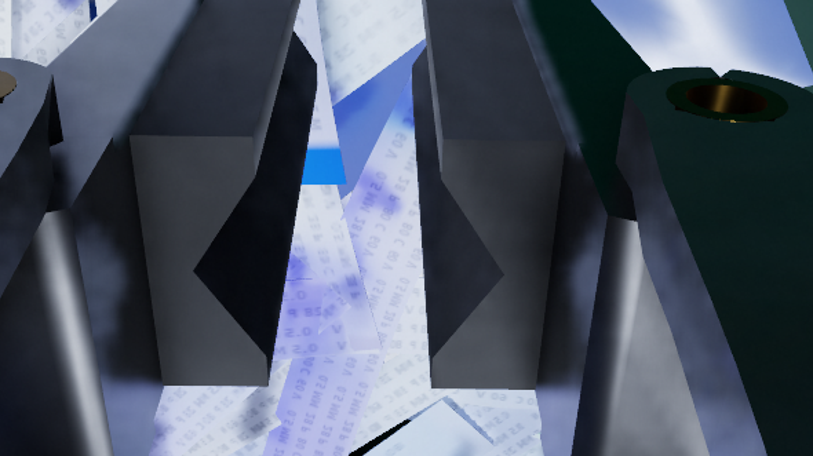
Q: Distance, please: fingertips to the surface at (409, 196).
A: 56 millimeters.
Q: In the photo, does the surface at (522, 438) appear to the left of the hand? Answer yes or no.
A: No.
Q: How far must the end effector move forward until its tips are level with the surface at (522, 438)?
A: 39 millimeters.
